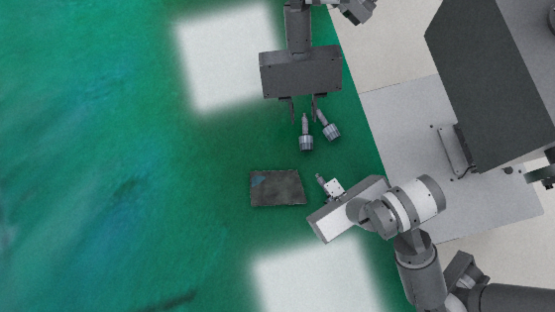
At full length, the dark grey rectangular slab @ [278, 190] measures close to 12cm.
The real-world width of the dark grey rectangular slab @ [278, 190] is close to 8cm.
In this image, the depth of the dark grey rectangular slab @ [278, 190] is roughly 98cm.
